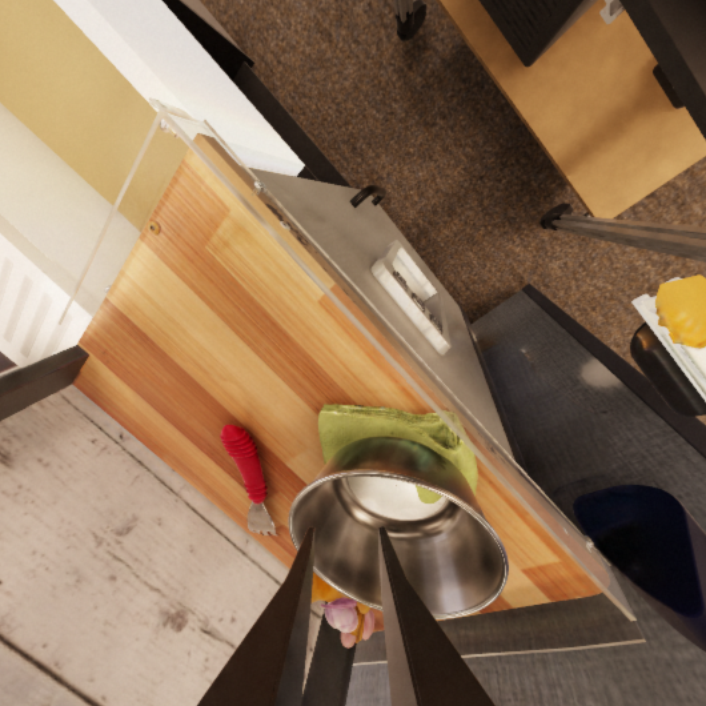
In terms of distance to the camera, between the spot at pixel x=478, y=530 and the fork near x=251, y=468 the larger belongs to the fork near x=251, y=468.
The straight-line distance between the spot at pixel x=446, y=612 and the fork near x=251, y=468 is 15.6 centimeters.
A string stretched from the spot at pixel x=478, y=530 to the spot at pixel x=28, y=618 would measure 27.1 centimeters.
